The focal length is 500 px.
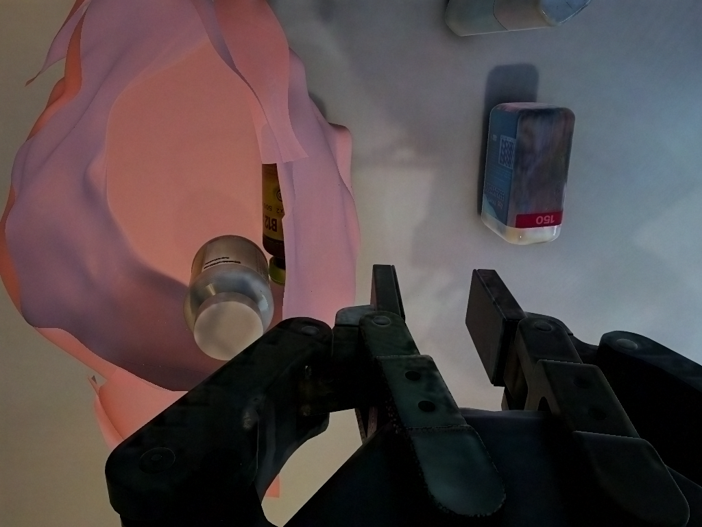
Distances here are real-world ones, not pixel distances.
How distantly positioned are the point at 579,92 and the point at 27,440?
1.669 ft

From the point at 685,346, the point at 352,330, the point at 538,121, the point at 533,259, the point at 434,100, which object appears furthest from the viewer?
the point at 685,346

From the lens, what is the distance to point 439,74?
35.6 cm

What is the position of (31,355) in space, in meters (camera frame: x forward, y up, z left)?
(0.371, -0.068, 0.237)

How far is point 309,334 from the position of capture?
11.6 centimetres

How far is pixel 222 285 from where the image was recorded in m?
0.298

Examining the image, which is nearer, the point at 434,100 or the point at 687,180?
the point at 434,100

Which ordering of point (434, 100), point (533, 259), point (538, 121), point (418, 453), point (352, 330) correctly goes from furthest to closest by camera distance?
1. point (533, 259)
2. point (434, 100)
3. point (538, 121)
4. point (352, 330)
5. point (418, 453)

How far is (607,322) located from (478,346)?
379 millimetres

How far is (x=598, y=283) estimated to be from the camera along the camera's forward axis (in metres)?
0.455

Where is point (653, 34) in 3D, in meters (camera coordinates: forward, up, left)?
(0.378, 0.173, -0.229)

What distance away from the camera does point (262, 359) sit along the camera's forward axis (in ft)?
0.347

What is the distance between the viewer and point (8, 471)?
40.2 centimetres

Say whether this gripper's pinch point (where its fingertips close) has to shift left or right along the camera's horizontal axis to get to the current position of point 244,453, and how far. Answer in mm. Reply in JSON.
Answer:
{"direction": "left", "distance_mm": 44}

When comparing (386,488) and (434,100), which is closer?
(386,488)

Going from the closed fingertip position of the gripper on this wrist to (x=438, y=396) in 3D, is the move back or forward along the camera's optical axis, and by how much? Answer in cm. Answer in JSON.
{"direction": "back", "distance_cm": 8.1}

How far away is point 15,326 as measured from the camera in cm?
36.0

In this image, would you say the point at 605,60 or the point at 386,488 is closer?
the point at 386,488

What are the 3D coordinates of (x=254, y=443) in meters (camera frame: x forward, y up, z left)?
(0.083, -0.030, 0.016)

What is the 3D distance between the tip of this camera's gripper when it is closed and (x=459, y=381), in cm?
31.8

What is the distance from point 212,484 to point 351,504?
0.022 m

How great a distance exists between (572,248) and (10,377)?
18.19 inches

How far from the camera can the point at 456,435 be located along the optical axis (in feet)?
0.257

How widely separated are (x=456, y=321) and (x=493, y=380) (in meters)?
0.302

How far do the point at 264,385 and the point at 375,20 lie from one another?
0.993 ft

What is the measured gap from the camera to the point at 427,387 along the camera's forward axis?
0.093 meters

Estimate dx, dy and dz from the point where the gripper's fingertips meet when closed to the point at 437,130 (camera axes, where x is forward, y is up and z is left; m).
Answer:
(0.200, 0.109, -0.037)
